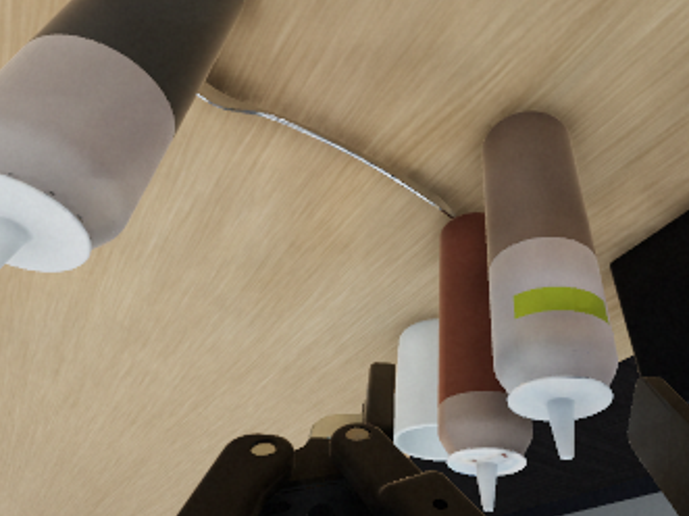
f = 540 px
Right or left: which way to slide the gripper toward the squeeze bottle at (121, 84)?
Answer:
left
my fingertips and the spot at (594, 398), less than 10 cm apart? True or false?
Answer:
True.
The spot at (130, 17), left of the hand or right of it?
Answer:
left
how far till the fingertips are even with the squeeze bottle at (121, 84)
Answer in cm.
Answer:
0.9
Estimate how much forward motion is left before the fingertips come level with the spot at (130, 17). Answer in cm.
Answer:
2.8
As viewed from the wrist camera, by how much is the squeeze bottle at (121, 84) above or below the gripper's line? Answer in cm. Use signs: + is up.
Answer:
9.0
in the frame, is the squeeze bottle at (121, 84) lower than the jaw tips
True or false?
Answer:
False.
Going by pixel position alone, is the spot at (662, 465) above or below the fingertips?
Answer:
Below.
